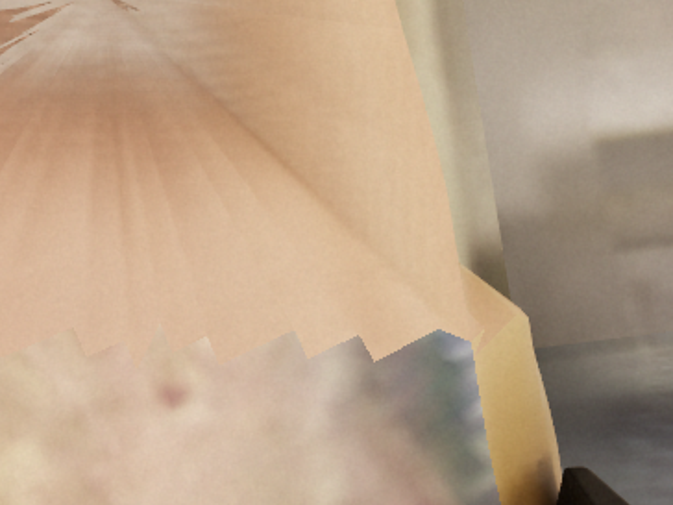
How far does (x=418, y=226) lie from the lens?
11.7 cm

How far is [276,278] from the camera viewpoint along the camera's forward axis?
11.1 cm

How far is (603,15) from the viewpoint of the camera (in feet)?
1.40

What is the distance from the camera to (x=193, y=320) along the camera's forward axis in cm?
10.9

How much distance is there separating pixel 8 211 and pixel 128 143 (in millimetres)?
15

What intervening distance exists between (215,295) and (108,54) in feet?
0.10

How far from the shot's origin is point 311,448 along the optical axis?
11.0 centimetres

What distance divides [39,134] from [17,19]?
1.5cm

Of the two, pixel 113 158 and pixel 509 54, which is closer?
pixel 113 158

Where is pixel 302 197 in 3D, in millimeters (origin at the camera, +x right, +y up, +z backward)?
(-4, 6, -115)

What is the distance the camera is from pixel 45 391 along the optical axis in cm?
10.5

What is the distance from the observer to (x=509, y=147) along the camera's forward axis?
428 millimetres

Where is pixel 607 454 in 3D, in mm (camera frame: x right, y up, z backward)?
(75, -56, -285)

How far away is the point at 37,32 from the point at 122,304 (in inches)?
1.34

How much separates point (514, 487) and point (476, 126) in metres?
0.06

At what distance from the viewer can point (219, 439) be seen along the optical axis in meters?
0.11

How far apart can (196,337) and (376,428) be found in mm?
22

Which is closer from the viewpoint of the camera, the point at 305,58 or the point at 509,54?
the point at 305,58

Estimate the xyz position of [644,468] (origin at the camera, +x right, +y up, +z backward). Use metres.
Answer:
(0.080, -0.056, -0.268)

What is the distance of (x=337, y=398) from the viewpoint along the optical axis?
11.1 cm
